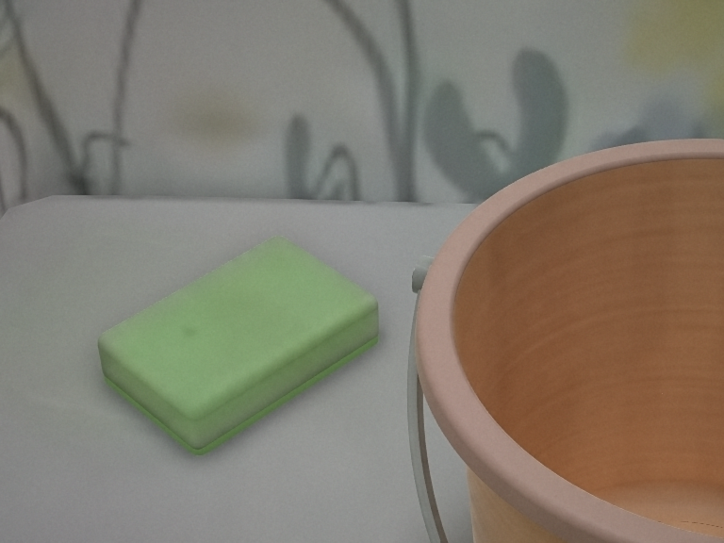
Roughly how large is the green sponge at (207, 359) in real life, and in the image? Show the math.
True size ≈ 10.9 cm
Edges: (134, 406), (340, 274)
Apparent size = √((340 - 134)² + (406 - 274)²) = 245 px
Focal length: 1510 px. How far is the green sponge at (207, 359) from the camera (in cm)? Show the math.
Distance from the camera = focal length · true size / apparent size = 1510 · 10.9 / 245 = 67.2 cm
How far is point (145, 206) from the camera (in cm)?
76.7
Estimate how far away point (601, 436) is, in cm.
57.5
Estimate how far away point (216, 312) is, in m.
0.660
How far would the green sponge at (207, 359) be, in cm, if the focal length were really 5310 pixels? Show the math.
Distance from the camera = focal length · true size / apparent size = 5310 · 10.9 / 245 = 236.2 cm
